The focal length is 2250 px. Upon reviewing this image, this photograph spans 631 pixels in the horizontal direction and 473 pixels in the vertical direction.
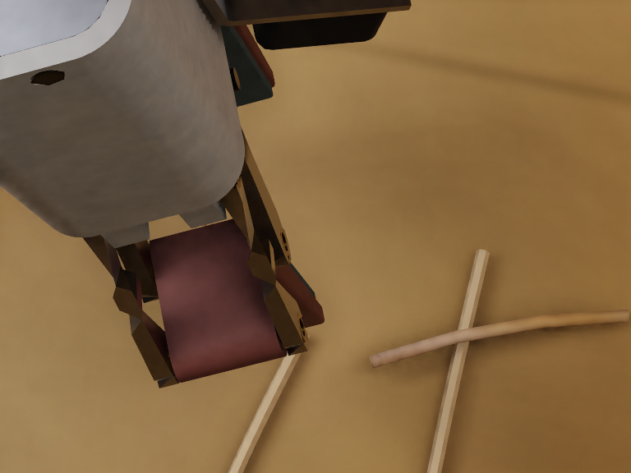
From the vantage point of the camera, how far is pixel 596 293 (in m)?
0.56

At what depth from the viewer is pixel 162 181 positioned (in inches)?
15.27

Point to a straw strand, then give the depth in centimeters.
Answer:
(251,438), 54.5 centimeters

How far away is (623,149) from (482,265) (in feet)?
0.16

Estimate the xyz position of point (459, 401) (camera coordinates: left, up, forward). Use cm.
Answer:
(-3.5, -4.1, 55.3)

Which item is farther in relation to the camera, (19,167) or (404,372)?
(404,372)

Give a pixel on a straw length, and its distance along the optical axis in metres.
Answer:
[449,406], 0.549 metres

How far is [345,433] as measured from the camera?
550 millimetres

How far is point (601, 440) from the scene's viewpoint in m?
0.55

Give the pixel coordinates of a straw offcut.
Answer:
(450, 340)

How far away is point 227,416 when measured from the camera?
21.66 inches

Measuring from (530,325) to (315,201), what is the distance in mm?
63

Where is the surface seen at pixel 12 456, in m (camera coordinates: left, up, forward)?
(0.073, -0.053, 0.545)

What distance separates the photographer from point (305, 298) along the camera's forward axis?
0.50m

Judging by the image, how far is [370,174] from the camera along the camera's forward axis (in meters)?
0.57

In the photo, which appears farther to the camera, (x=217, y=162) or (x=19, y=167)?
(x=217, y=162)

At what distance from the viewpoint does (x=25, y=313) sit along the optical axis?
0.56 meters

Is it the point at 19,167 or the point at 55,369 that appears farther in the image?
the point at 55,369

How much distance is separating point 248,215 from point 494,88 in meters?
0.17

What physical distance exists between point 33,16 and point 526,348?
25.1cm
